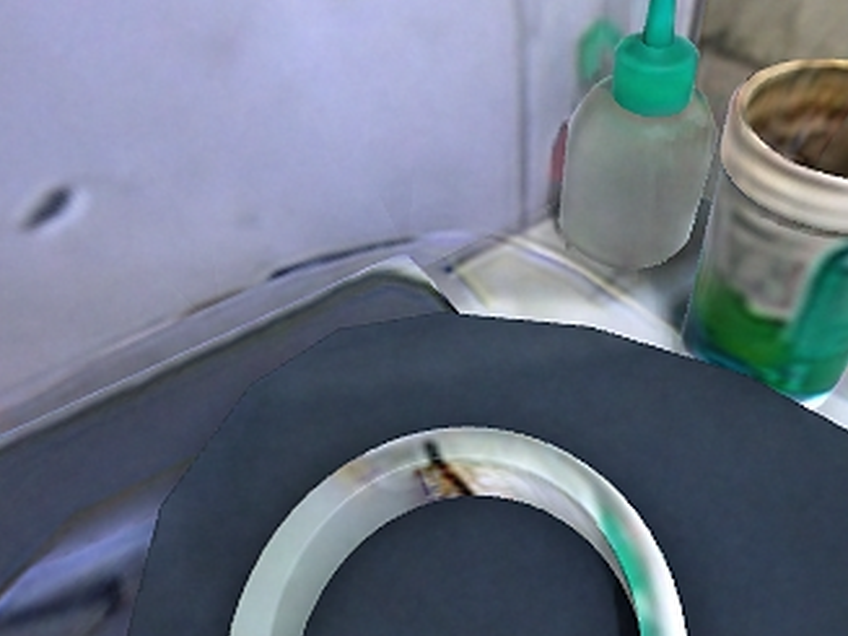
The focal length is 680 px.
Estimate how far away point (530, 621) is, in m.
0.141
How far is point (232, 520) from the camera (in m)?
0.157
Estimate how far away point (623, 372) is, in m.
0.182
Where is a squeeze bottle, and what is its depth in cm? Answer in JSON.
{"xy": [615, 149], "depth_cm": 20.4}
